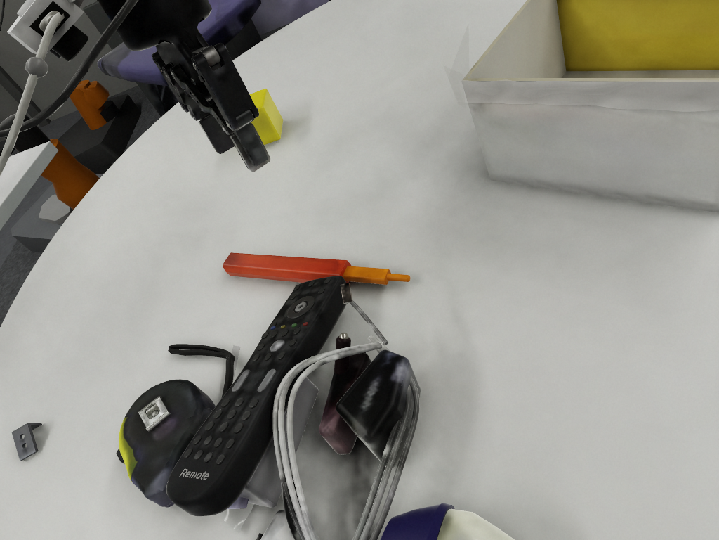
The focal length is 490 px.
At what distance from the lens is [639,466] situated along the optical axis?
0.855ft

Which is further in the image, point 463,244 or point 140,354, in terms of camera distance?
point 140,354

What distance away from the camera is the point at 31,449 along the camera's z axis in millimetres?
421

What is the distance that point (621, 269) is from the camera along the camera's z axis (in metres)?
0.340

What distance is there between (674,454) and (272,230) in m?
0.387

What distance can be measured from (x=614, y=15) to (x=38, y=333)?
663 millimetres

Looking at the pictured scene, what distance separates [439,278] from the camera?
15.43 inches

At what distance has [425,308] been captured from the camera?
14.88 inches

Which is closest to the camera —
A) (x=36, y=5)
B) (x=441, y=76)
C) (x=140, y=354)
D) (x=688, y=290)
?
(x=36, y=5)

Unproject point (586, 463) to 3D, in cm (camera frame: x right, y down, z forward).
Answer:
(12.5, 10.6, 27.0)

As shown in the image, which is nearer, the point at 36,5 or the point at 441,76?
the point at 36,5

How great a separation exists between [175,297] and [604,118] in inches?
16.13

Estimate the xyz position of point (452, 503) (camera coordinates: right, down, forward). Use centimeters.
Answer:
(5.3, 13.3, 28.1)

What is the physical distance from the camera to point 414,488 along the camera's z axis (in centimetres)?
29.4

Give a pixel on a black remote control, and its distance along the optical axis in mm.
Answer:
(248, 430), 290 mm

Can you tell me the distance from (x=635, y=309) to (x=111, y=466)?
0.400 m

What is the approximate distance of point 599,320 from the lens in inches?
12.66

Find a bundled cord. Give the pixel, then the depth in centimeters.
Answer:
(380,403), 28.2 centimeters

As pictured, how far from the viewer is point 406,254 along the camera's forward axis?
42.3 centimetres
